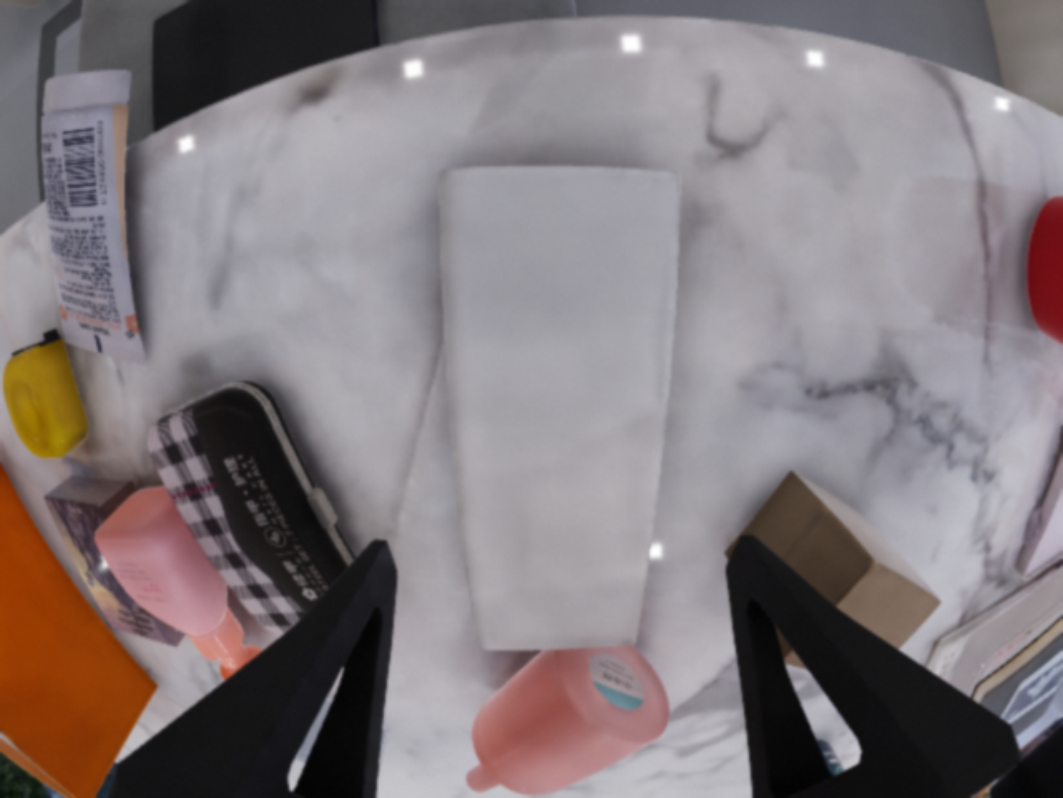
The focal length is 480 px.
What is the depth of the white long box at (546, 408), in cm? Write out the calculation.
True span ≈ 5.4 cm
Endpoints: (448, 408), (667, 408)
Span in pixels = 667 - 448 = 219 px
Depth = focal length · true span / span in pixels = 480 · 5.4 / 219 = 11.8 cm
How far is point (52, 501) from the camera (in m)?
0.138
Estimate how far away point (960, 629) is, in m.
0.198
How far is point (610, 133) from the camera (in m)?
0.118
